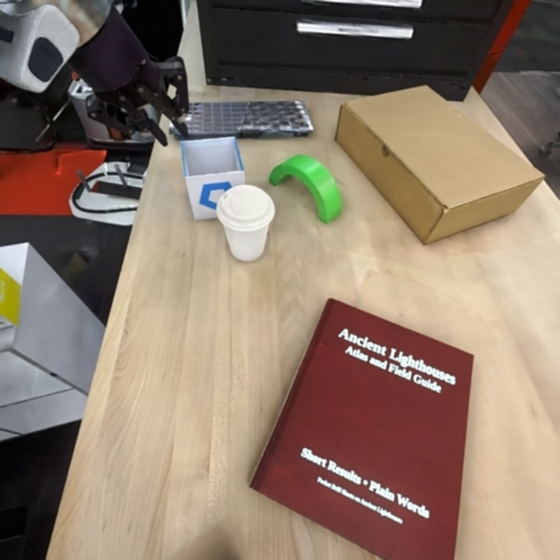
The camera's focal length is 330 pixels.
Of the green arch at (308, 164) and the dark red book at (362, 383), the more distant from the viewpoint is the green arch.
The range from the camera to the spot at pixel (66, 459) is 1108 mm.
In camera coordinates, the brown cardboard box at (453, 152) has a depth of 572 mm.
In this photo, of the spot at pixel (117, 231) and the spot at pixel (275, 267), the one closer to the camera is the spot at pixel (275, 267).
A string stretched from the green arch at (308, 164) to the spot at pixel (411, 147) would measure 188 mm.
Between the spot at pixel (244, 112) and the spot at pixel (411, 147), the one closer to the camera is the spot at pixel (411, 147).
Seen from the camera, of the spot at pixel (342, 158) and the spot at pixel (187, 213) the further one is the spot at pixel (342, 158).
